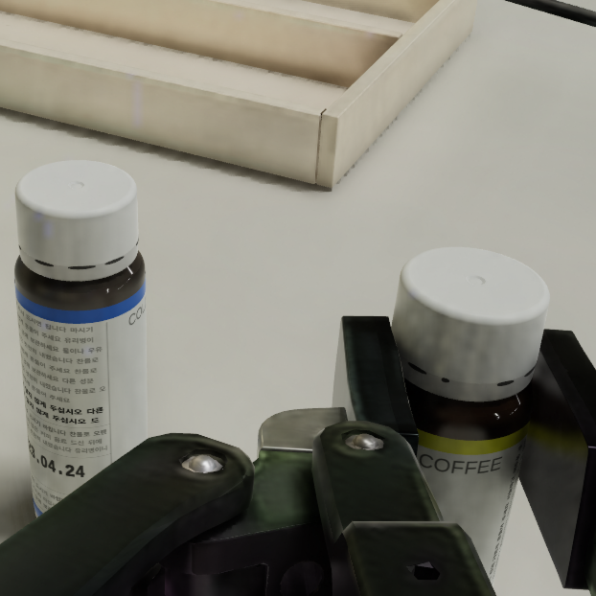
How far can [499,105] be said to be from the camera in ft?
1.459

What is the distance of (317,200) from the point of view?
36.8 cm

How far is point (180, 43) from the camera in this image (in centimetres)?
46.6

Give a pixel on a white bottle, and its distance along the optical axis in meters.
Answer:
(74,395), 0.210 meters

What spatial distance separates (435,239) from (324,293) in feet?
0.164

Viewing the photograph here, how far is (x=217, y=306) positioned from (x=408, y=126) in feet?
0.471

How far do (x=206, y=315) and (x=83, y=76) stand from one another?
0.124m

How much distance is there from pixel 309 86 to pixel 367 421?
323mm

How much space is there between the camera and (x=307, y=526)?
121mm

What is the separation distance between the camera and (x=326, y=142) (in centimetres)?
36.4

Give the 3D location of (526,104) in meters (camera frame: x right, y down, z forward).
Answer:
(0.091, -0.077, 0.447)

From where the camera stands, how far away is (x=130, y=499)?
11.3cm

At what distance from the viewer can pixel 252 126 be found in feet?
1.219

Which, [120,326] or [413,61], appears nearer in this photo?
[120,326]

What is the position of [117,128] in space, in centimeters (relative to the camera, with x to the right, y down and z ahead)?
(-6.3, -5.9, 39.4)

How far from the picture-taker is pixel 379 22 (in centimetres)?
51.4

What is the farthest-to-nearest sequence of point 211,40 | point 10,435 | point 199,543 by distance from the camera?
1. point 211,40
2. point 10,435
3. point 199,543

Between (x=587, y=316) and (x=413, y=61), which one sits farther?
(x=413, y=61)
